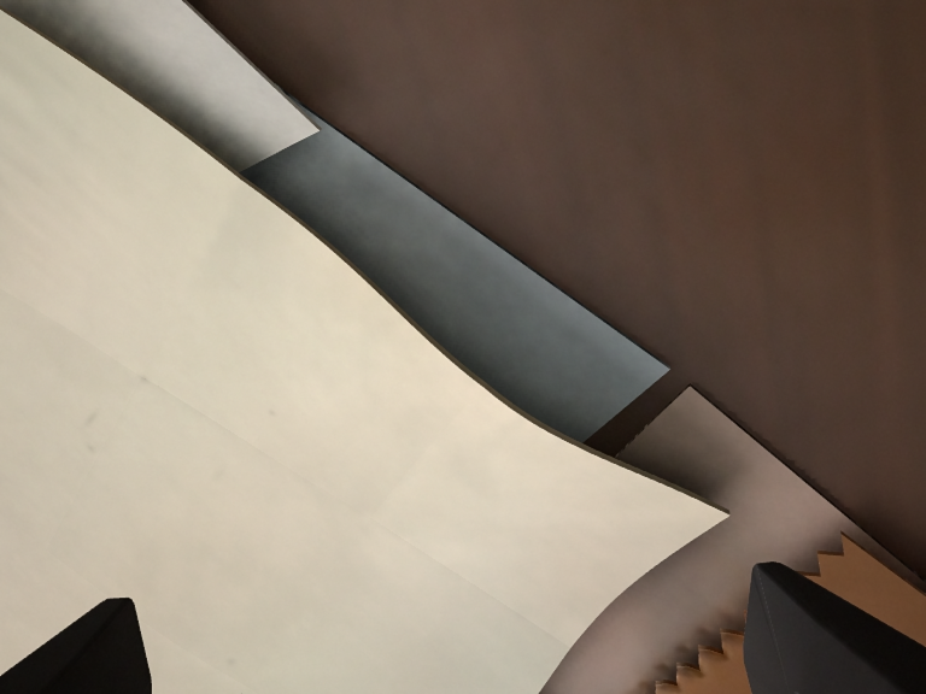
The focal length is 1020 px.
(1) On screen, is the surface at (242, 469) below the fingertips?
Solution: no
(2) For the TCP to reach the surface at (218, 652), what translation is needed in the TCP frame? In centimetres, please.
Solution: left by 5.5 cm / down by 10.7 cm / forward by 11.1 cm
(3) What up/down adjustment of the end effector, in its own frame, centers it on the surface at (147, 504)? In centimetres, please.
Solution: down by 6.6 cm
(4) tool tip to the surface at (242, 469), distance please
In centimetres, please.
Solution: 13.4 cm
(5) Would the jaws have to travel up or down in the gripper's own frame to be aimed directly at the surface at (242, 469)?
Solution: down
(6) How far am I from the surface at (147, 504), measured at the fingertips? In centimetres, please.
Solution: 15.3 cm
